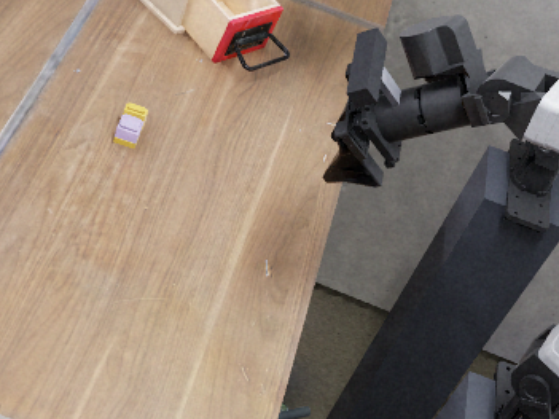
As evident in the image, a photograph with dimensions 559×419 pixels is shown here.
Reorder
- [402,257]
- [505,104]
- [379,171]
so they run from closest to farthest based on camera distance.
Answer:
[505,104] → [379,171] → [402,257]

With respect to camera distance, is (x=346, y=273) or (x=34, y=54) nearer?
(x=34, y=54)

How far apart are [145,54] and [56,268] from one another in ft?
1.582

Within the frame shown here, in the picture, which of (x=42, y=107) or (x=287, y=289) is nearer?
(x=287, y=289)

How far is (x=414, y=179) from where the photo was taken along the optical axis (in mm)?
2397

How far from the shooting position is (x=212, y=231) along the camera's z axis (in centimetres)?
144.7

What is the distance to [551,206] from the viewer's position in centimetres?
172.2

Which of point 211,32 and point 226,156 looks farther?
point 211,32

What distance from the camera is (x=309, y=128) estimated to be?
167.0 centimetres

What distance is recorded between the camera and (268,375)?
130.6 cm

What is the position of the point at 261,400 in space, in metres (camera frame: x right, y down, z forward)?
(-0.021, 0.229, 1.277)

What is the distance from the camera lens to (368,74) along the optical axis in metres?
1.136

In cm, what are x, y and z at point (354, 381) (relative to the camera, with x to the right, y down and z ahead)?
(15.2, 35.0, 218.1)

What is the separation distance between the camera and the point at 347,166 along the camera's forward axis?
1.254 m

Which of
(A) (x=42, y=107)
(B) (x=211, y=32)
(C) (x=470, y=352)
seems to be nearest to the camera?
(A) (x=42, y=107)

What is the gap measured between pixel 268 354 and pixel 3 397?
0.333 m

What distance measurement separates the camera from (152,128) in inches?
61.31

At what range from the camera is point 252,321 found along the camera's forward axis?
1.359 meters

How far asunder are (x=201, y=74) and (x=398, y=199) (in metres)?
0.879

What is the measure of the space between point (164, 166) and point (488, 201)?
525 mm

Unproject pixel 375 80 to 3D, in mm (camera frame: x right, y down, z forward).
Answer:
(103, -139, 1146)

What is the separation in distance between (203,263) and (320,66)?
0.534 m

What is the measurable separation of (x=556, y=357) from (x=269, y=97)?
2.173 feet
